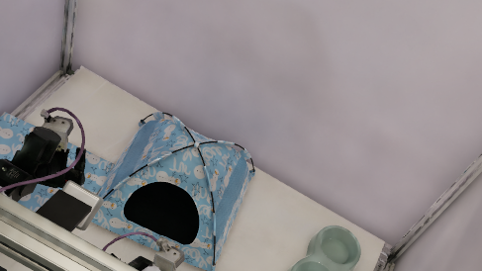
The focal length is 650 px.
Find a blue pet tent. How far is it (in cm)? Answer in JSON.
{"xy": [162, 200], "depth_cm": 187.0}
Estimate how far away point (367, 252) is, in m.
2.065
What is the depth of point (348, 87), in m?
1.752
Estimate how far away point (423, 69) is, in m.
1.629
